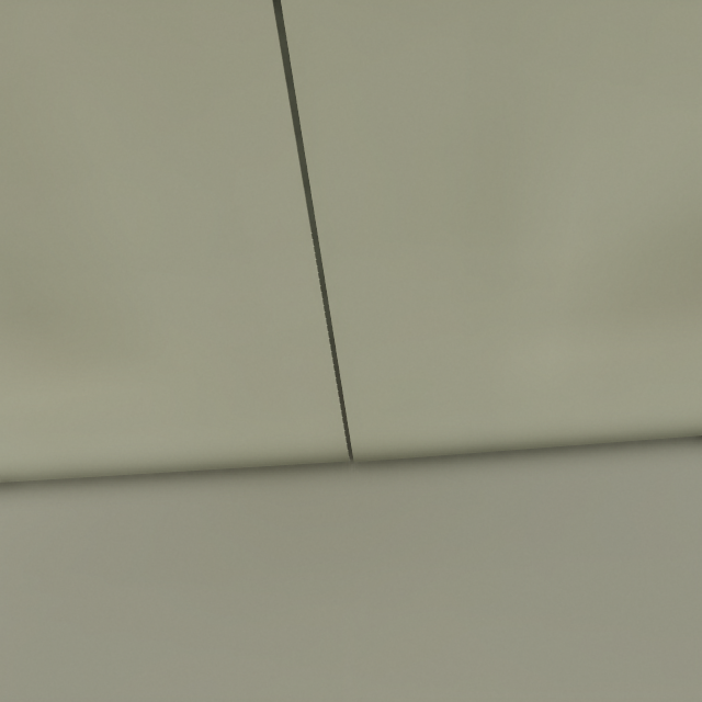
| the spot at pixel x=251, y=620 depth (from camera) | 10.9 centimetres |
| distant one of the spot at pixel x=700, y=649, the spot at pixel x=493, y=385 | The spot at pixel x=493, y=385 |
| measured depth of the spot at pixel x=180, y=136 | 9.6 centimetres |
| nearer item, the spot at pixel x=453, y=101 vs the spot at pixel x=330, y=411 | The spot at pixel x=453, y=101 |
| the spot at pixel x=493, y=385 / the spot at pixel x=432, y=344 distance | 2.6 centimetres |
